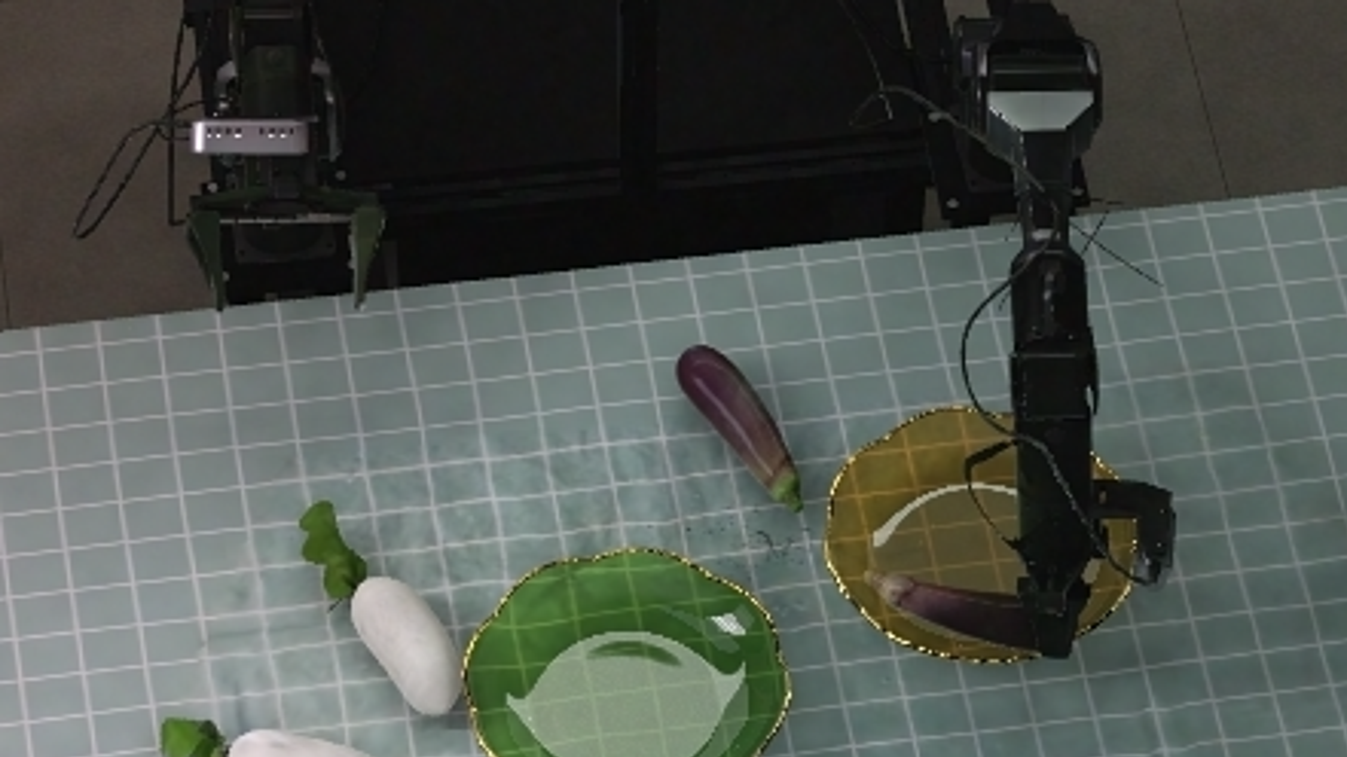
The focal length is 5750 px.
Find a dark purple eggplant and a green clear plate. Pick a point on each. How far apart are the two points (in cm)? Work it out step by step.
Dark purple eggplant: pixel (1015, 627), depth ≈ 434.4 cm
Green clear plate: pixel (694, 682), depth ≈ 441.2 cm
Gap across the image ≈ 24.9 cm
Depth gap = 441.2 - 434.4 = 6.8 cm
Total distance = sqrt(gap across the image^2 + depth gap^2) = sqrt(24.9^2 + 6.8^2) = 25.8 cm
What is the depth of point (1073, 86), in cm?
432.6
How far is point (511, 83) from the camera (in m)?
4.805
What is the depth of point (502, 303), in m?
4.619
